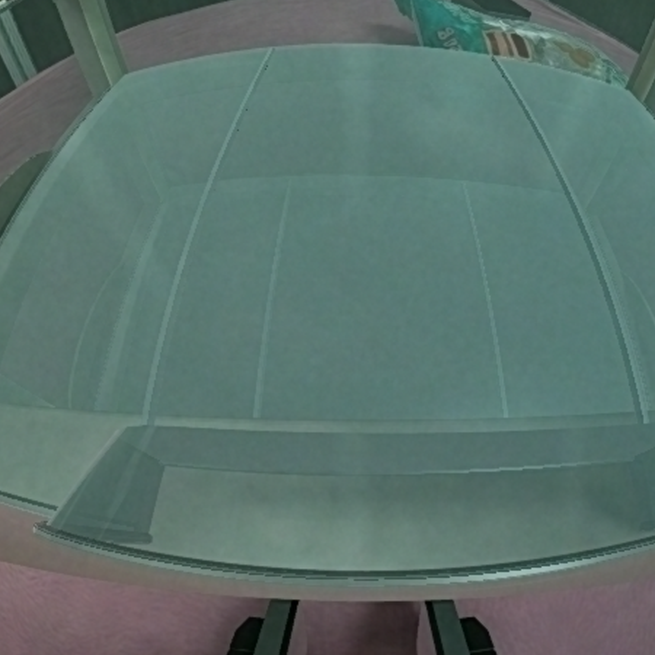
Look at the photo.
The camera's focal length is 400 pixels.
tool-frame move to the spot at (102, 44): Left: 3 inches, up: 7 inches, forward: 2 inches.
shift to point the jaws at the spot at (106, 70): Left: 4 inches, up: 6 inches.
forward reach from the fingertips to the spot at (106, 70): 2 inches.
